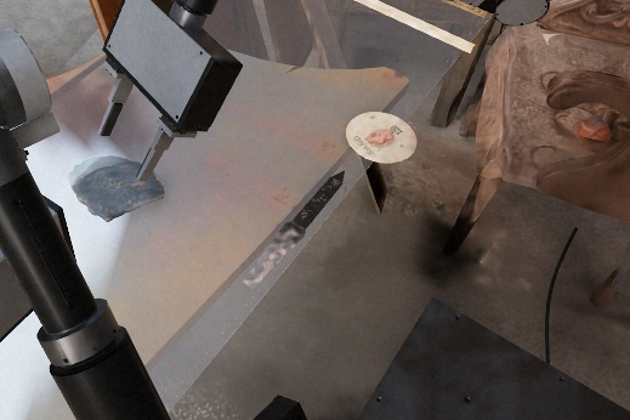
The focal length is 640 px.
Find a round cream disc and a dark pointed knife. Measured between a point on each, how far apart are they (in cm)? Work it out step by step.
Round cream disc: pixel (379, 152), depth ≈ 82.8 cm
Dark pointed knife: pixel (294, 228), depth ≈ 74.5 cm
Gap in the image plane ≈ 15.1 cm
Depth gap = 82.8 − 74.5 = 8.3 cm
Total distance = √(gap in the image plane² + depth gap²) = √(15.1² + 8.3²) = 17.2 cm
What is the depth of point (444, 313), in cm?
124.5
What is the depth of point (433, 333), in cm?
121.8
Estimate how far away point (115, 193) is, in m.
0.753
